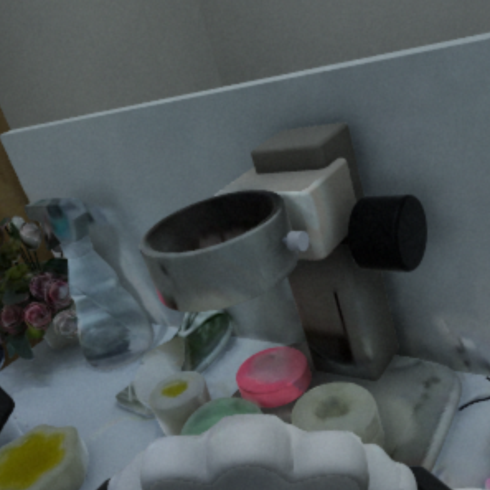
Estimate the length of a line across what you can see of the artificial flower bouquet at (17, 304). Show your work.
Physical span ≈ 15.8 cm
Endpoints: (1, 221), (28, 359)
Span in the image = √((28 − 1)² + (359 − 221)²) = 141 px
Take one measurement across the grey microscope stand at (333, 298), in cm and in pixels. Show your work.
Physical span ≈ 23.0 cm
Endpoints: (229, 184), (450, 426)
Span in the image = √((450 − 229)² + (426 − 184)²) = 328 px
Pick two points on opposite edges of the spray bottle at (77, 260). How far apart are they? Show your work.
Physical span ≈ 18.8 cm
Endpoints: (47, 199), (129, 362)
Span in the image = √((129 − 47)² + (362 − 199)²) = 182 px
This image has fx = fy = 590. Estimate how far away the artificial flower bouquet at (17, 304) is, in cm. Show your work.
Distance = focal length × physical span / span in the image = 590 × 15.8 / 141 = 66.1 cm
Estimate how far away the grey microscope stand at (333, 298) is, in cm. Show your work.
Distance = focal length × physical span / span in the image = 590 × 23.0 / 328 = 41.4 cm
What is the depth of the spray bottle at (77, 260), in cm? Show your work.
Distance = focal length × physical span / span in the image = 590 × 18.8 / 182 = 60.9 cm
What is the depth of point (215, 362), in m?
0.59
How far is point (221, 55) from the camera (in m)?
1.46
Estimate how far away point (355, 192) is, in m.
0.42
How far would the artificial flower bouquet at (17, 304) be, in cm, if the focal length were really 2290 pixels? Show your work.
Distance = focal length × physical span / span in the image = 2290 × 15.8 / 141 = 256.6 cm
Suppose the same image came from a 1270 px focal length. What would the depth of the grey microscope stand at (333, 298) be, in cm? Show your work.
Distance = focal length × physical span / span in the image = 1270 × 23.0 / 328 = 89.1 cm
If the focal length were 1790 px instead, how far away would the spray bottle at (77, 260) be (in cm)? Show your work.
Distance = focal length × physical span / span in the image = 1790 × 18.8 / 182 = 184.9 cm
